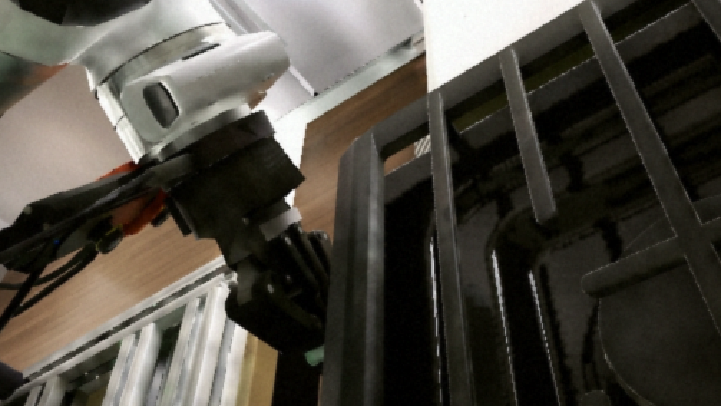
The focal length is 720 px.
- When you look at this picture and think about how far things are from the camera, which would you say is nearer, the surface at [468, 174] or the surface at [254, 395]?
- The surface at [468, 174].
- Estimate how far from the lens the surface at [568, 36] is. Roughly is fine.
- Approx. 40 cm.
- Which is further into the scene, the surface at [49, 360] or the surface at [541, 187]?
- The surface at [49, 360].
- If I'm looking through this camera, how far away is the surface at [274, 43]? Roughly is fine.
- Approx. 37 cm.
